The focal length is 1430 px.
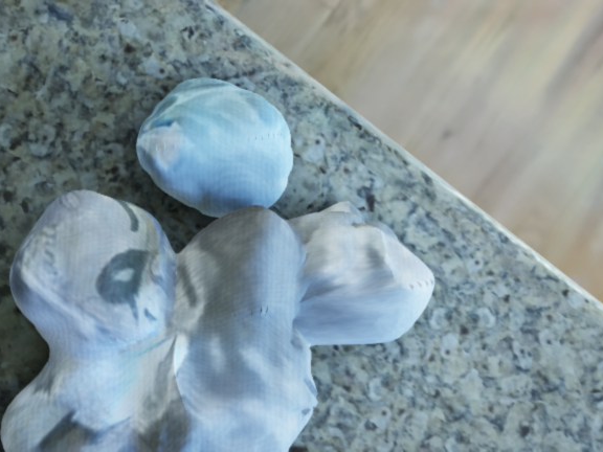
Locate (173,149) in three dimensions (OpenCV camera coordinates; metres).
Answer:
(-0.076, -0.046, 0.851)

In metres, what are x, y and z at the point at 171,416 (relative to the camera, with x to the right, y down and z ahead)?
(-0.076, 0.111, 0.832)

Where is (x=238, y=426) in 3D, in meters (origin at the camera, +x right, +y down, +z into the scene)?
(-0.037, 0.117, 0.835)

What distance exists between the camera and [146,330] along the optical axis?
2.741 ft

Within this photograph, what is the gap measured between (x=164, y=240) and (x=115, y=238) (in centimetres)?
4.1

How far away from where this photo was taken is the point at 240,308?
843 mm

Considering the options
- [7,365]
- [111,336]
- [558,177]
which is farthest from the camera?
[558,177]

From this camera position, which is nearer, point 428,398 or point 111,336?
point 111,336

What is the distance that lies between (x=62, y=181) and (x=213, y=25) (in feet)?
0.462

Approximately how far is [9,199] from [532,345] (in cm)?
35.2

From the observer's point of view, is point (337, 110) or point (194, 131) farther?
point (337, 110)

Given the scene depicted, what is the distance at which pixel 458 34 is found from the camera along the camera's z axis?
6.143ft

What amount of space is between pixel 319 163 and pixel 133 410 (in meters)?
0.206

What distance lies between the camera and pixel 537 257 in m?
0.958

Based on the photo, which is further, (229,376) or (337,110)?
(337,110)

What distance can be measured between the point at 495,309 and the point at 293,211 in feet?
0.488

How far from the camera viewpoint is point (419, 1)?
1.867 meters

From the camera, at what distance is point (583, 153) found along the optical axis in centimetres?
188.9

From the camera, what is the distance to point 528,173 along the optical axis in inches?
73.69

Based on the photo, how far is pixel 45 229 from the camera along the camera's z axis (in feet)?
2.714

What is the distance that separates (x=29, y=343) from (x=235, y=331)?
13.9 centimetres

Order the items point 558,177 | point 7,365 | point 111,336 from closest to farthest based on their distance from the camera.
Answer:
1. point 111,336
2. point 7,365
3. point 558,177

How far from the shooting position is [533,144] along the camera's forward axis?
187.7cm
